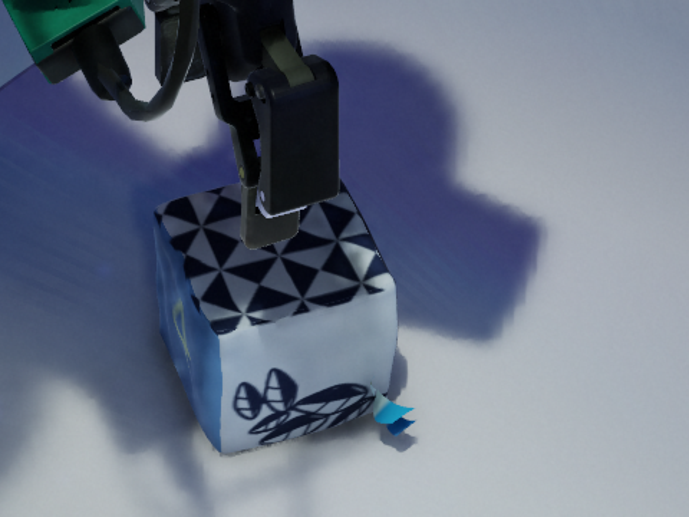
(1) In this picture, how far from the camera is the surface at 111,374? Reply in plain English.
Solution: Estimated at 1.20 metres.
(2) What's the distance to the surface at 408,240 from the camera position? Reply in plain English.
Solution: The surface at 408,240 sits about 1.26 metres away.
(3) How far do you reckon the surface at 652,49 is from the surface at 408,240? Reply in plain English.
Solution: approx 0.18 metres
(4) camera to the surface at 652,49 distance pls
Reply in plain English.
Solution: Approximately 1.36 metres.
(5) Tell me how far it is between the surface at 431,236 and the surface at 422,38. Reply in plain English.
Solution: Estimated: 0.13 metres.
(6) How far does the camera sit from the surface at 431,236? Reply in plain English.
Solution: Roughly 1.27 metres.
